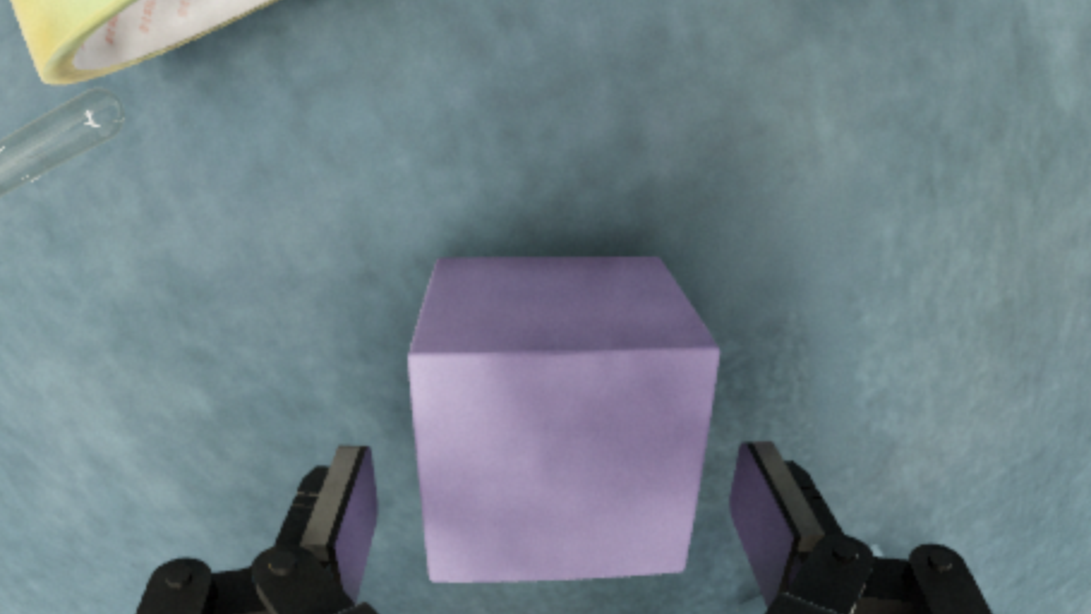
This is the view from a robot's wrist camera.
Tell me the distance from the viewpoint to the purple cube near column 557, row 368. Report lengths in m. 0.151
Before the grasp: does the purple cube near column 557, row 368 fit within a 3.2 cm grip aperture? no
